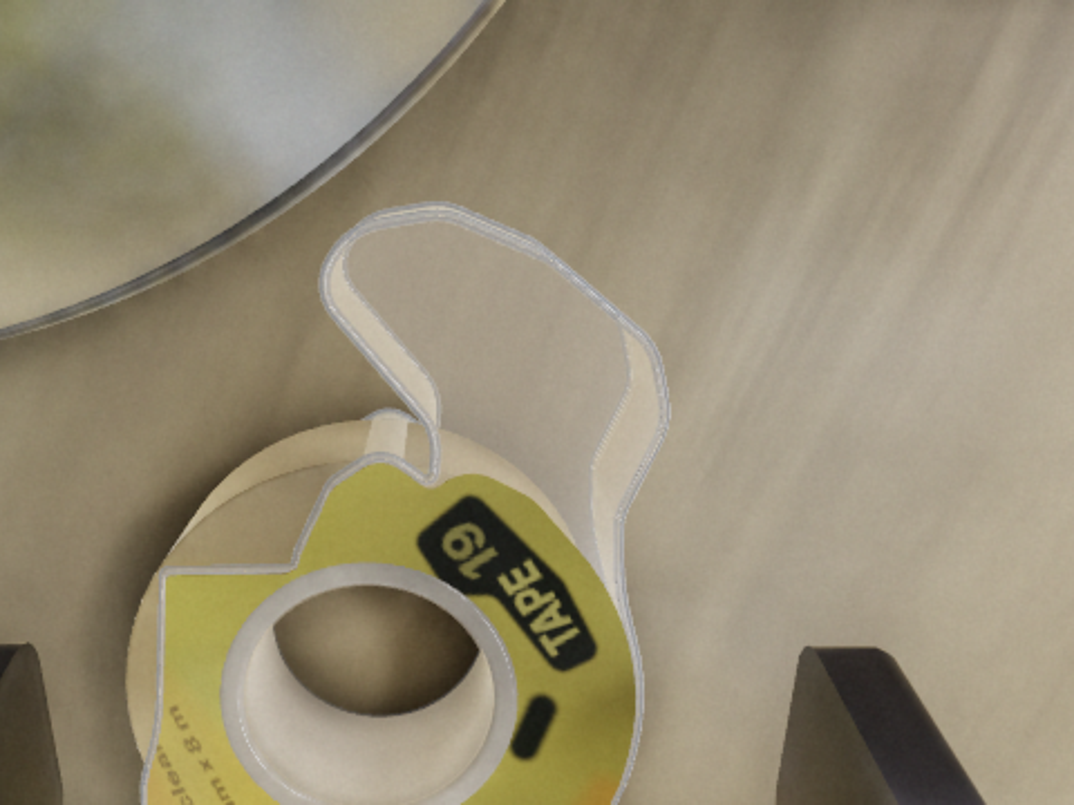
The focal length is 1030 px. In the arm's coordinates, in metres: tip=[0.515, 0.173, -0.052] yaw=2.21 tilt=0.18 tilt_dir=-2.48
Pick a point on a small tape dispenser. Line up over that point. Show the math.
Small tape dispenser: pixel (491, 323)
Going straight down, the gripper lands at: (424, 593)
Gap right in the picture ≈ 0.006 m
Gap up in the picture ≈ 0.035 m
Picture right, in the arm's axes = (cos(yaw), sin(yaw)) = (cos(2.21), sin(2.21)) = (-0.597, 0.803)
Picture up, in the arm's axes = (-sin(yaw), cos(yaw)) = (-0.803, -0.597)
Move = gap right × picture right + gap up × picture up = 0.006 × (-0.597, 0.803) + 0.035 × (-0.803, -0.597) = (-0.032, -0.016) m
Target = tip + move = (0.515, 0.173) + (-0.032, -0.016) = (0.483, 0.157) m
Length of the move = √((-0.032)² + (-0.016)²) = 0.036 m
Lined up before moving (within 0.02 m)? 0.036 ≥ 0.02, so no
